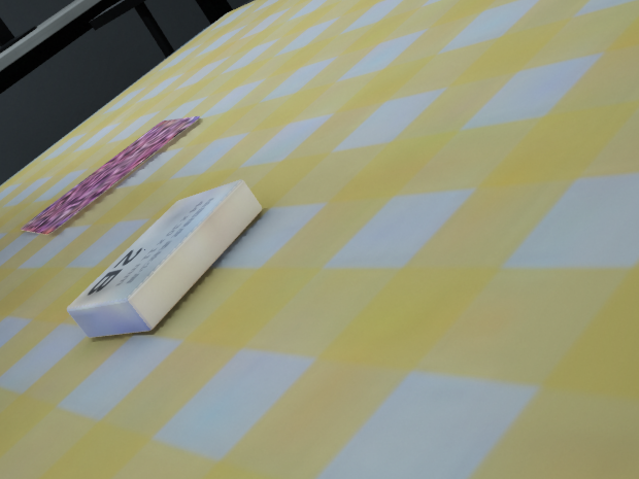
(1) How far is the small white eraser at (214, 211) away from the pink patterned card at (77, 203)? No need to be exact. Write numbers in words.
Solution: eighteen centimetres
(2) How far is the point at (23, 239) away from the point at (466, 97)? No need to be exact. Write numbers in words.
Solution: twenty-six centimetres
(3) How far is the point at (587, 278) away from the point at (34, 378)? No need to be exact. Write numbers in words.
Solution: seventeen centimetres
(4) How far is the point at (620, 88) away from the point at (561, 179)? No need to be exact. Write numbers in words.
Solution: three centimetres
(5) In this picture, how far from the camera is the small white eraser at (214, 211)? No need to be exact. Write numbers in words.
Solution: twenty-seven centimetres
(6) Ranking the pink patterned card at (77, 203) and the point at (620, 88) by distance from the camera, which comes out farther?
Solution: the pink patterned card at (77, 203)
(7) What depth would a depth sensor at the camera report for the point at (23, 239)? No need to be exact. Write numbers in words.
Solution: forty-five centimetres
